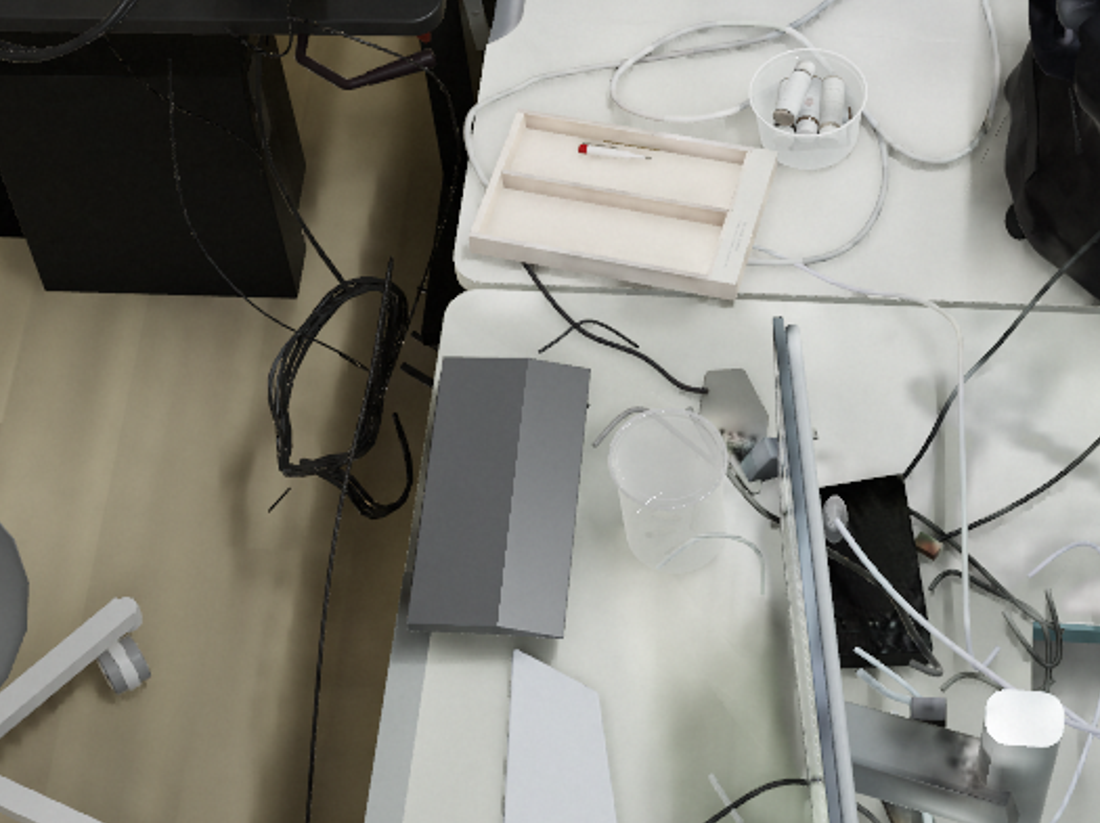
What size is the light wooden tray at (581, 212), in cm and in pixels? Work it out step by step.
True size ≈ 28.5 cm
Edges: (492, 177), (758, 226)
Size in the image = √((758 − 492)² + (226 − 177)²) = 270 px
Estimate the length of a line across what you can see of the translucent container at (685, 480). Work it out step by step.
True size ≈ 10.2 cm
Edges: (620, 497), (726, 470)
Size in the image = √((726 − 620)² + (497 − 470)²) = 109 px
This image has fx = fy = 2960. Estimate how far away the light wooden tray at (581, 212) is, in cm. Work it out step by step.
Distance from the camera = focal length × true size ÷ size in the image = 2960 × 28.5 ÷ 270 = 312.4 cm
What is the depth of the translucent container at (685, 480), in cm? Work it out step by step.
Distance from the camera = focal length × true size ÷ size in the image = 2960 × 10.2 ÷ 109 = 277.0 cm
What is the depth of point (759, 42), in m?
3.193
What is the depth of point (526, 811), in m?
2.689
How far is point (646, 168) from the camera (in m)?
3.112
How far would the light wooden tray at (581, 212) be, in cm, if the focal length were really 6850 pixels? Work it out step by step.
Distance from the camera = focal length × true size ÷ size in the image = 6850 × 28.5 ÷ 270 = 723.1 cm
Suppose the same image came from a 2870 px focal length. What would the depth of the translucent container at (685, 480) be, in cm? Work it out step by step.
Distance from the camera = focal length × true size ÷ size in the image = 2870 × 10.2 ÷ 109 = 268.6 cm
